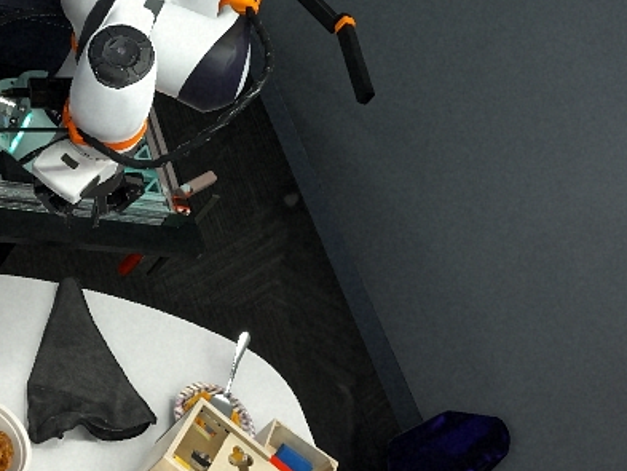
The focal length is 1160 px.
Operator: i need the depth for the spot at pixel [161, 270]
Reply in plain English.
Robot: The range from the camera to the spot at pixel [161, 270] is 3.14 m.
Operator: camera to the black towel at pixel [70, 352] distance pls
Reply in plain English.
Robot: The camera sees the black towel at pixel [70, 352] at a depth of 1.80 m.
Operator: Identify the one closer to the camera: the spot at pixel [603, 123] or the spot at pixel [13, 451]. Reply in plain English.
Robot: Looking at the spot at pixel [603, 123] and the spot at pixel [13, 451], what sits nearer the lens is the spot at pixel [13, 451].
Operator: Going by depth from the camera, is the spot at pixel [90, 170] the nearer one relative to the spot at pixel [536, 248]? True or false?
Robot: True.
